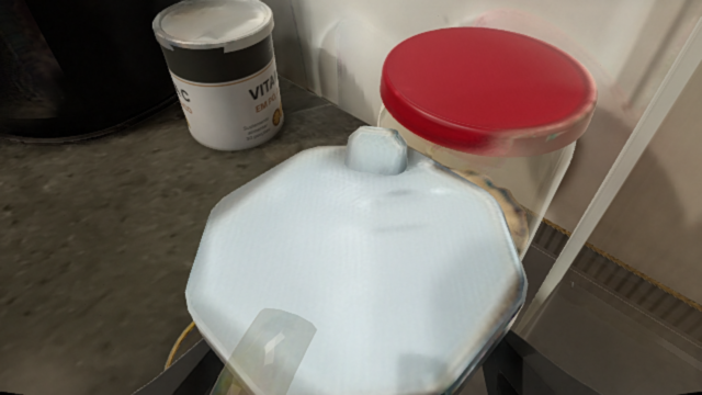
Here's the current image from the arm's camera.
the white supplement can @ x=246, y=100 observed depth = 14.0 inches.
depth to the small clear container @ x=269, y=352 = 2.4 inches.
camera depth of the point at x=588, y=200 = 12.0 inches.
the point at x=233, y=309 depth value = 3.7 inches.
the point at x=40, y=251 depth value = 12.1 inches.
